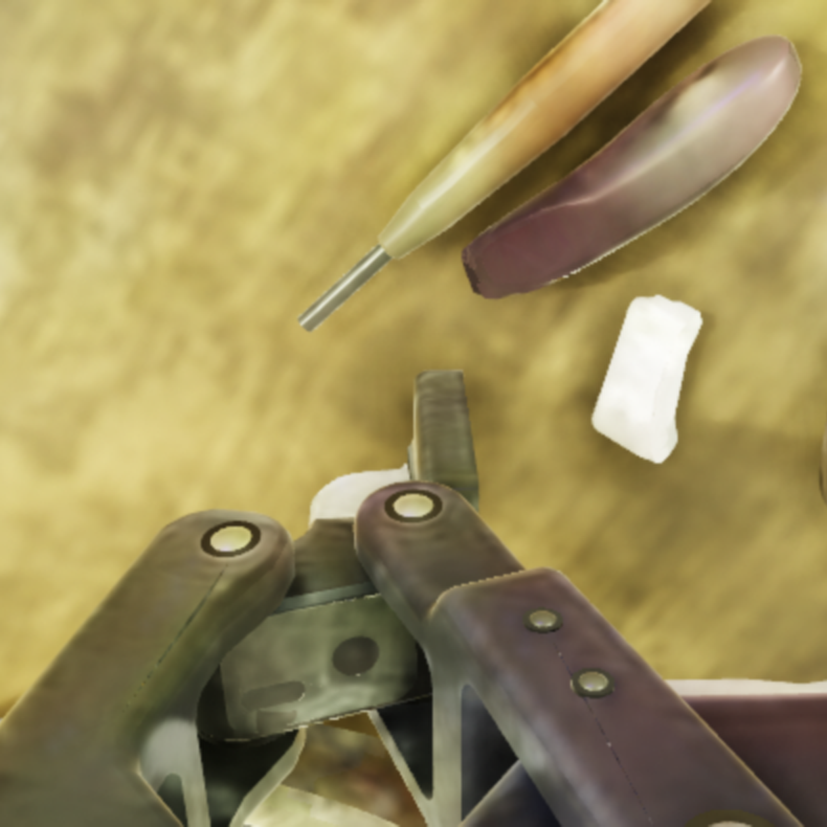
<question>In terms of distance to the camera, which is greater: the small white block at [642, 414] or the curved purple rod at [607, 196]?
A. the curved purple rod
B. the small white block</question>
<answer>B.</answer>
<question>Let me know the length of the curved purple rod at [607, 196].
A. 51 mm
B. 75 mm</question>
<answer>A.</answer>
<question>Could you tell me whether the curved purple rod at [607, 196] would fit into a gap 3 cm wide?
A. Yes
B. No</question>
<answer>A.</answer>
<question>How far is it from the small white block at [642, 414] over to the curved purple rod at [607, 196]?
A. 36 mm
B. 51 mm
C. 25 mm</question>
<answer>A.</answer>
